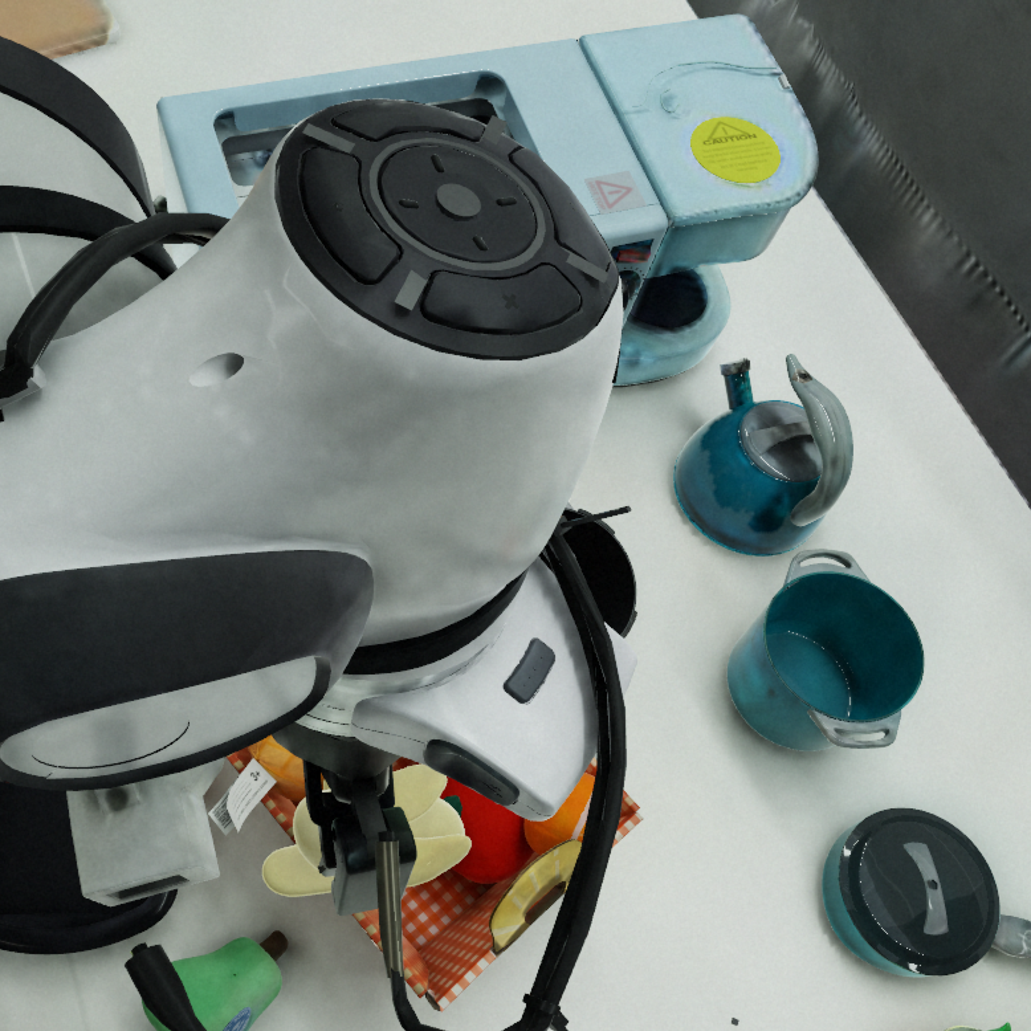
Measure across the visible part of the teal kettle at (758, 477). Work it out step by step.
True span: about 14.7 cm
Opposite edges: (726, 548), (807, 372)
Span in the image = sqrt((807 - 726)^2 + (548 - 372)^2) = 194 px
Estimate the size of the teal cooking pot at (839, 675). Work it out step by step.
True span: about 13.3 cm
Opposite edges: (779, 745), (883, 590)
Span in the image = sqrt((883 - 779)^2 + (745 - 590)^2) = 187 px
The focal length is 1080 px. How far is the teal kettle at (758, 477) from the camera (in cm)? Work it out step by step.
Depth = focal length * true span / span in the image = 1080 * 14.7 / 194 = 81.8 cm
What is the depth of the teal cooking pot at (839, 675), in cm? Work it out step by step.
Depth = focal length * true span / span in the image = 1080 * 13.3 / 187 = 76.8 cm
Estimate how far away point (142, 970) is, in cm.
30.8
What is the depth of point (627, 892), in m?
0.75
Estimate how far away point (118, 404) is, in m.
0.20
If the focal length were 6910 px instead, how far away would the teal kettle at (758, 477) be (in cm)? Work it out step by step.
Depth = focal length * true span / span in the image = 6910 * 14.7 / 194 = 523.6 cm
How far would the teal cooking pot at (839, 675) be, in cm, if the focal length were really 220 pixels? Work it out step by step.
Depth = focal length * true span / span in the image = 220 * 13.3 / 187 = 15.6 cm
